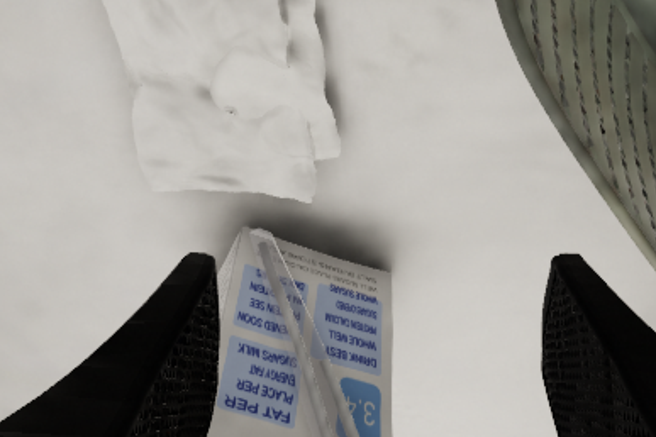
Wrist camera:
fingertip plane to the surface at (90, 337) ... 6 inches
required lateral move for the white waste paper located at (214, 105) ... Left
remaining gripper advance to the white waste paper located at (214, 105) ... 4 inches
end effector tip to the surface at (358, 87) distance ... 5 inches
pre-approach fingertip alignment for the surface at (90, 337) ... Left by 5 inches; down by 6 inches
